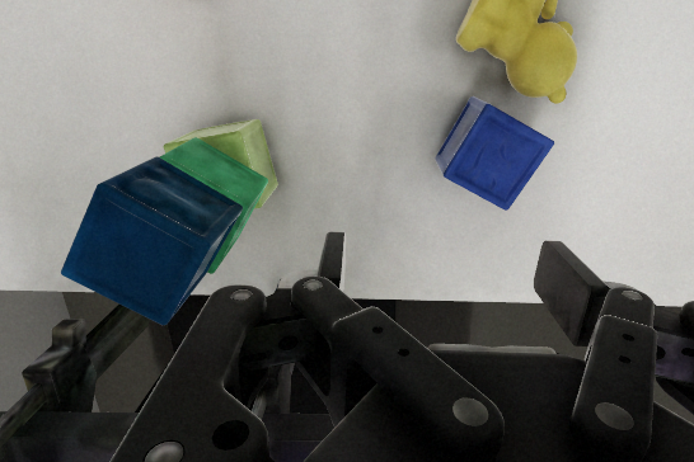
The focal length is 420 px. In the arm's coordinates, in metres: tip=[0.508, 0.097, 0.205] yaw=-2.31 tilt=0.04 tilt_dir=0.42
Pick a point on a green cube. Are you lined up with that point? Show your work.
Green cube: at (209, 164)
Where the gripper would land: (410, 152)
Offset right in the image ≈ -0.129 m
Offset up in the image ≈ 0.005 m (as if seen from straight overhead; perspective puts the point's pixel below the landing spot)
Image right, in the arm's axes = (cos(yaw), sin(yaw)) = (cos(-2.31), sin(-2.31)) = (-0.674, -0.739)
Image up, in the arm's axes = (-sin(yaw), cos(yaw)) = (0.739, -0.674)
Move = offset right × image right + offset up × image up = -0.129 × (-0.674, -0.739) + 0.005 × (0.739, -0.674) = (0.091, 0.092) m
New position = tip + move = (0.508, 0.097) + (0.091, 0.092) = (0.599, 0.189) m
Length of the move = √(0.091² + 0.092²) = 0.129 m
Lined up (within 0.02 m)? 0.129 ≥ 0.02, so no
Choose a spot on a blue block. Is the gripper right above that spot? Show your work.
Blue block: at (496, 158)
Where the gripper would land: (410, 152)
Offset right in the image ≈ 0.053 m
Offset up in the image ≈ 0.010 m
Image right, in the arm's axes = (cos(yaw), sin(yaw)) = (cos(-2.31), sin(-2.31)) = (-0.674, -0.739)
Image up, in the arm's axes = (-sin(yaw), cos(yaw)) = (0.739, -0.674)
Move = offset right × image right + offset up × image up = 0.053 × (-0.674, -0.739) + 0.010 × (0.739, -0.674) = (-0.028, -0.046) m
New position = tip + move = (0.508, 0.097) + (-0.028, -0.046) = (0.480, 0.051) m
Length of the move = √((-0.028)² + (-0.046)²) = 0.054 m
Lined up (within 0.02 m)? 0.054 ≥ 0.02, so no
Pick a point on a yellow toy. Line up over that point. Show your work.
Yellow toy: at (552, 53)
Where the gripper would land: (410, 152)
Offset right in the image ≈ 0.080 m
Offset up in the image ≈ 0.076 m
Image right, in the arm's axes = (cos(yaw), sin(yaw)) = (cos(-2.31), sin(-2.31)) = (-0.674, -0.739)
Image up, in the arm's axes = (-sin(yaw), cos(yaw)) = (0.739, -0.674)
Move = offset right × image right + offset up × image up = 0.080 × (-0.674, -0.739) + 0.076 × (0.739, -0.674) = (0.002, -0.110) m
New position = tip + move = (0.508, 0.097) + (0.002, -0.110) = (0.510, -0.013) m
Length of the move = √(0.002² + (-0.110)²) = 0.110 m
Already lined up (within 0.02 m)? 0.110 ≥ 0.02, so no
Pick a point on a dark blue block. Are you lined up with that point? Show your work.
Dark blue block: at (122, 260)
Where the gripper would land: (410, 152)
Offset right in the image ≈ -0.145 m
Offset up in the image ≈ -0.025 m
Image right, in the arm's axes = (cos(yaw), sin(yaw)) = (cos(-2.31), sin(-2.31)) = (-0.674, -0.739)
Image up, in the arm's axes = (-sin(yaw), cos(yaw)) = (0.739, -0.674)
Move = offset right × image right + offset up × image up = -0.145 × (-0.674, -0.739) + (-0.025) × (0.739, -0.674) = (0.079, 0.124) m
New position = tip + move = (0.508, 0.097) + (0.079, 0.124) = (0.587, 0.221) m
Length of the move = √(0.079² + 0.124²) = 0.147 m
Lined up (within 0.02 m)? 0.147 ≥ 0.02, so no
